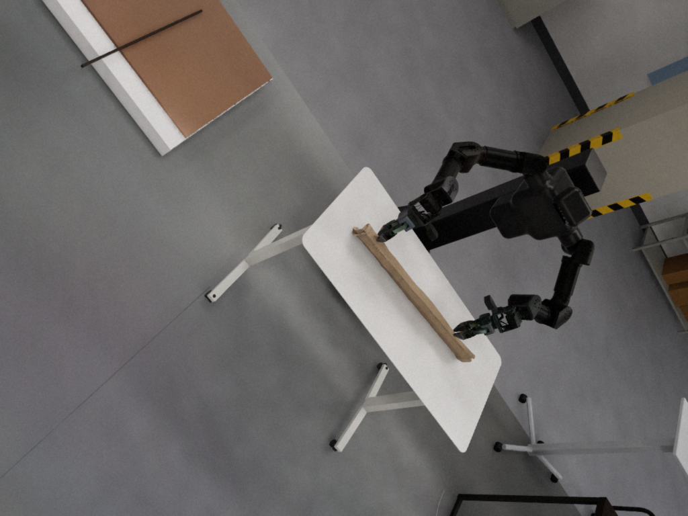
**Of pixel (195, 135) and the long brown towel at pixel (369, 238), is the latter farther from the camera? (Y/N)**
N.

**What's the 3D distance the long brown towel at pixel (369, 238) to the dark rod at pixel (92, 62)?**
4.7 ft.

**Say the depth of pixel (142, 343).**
8.6 ft.

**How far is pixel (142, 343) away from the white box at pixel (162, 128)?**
3.2 ft.

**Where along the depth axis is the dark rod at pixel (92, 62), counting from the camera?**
8.7 ft.

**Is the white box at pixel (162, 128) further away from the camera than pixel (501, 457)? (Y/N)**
N.

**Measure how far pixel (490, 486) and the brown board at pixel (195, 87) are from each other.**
9.9 ft.

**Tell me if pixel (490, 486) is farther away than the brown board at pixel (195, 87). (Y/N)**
Y.

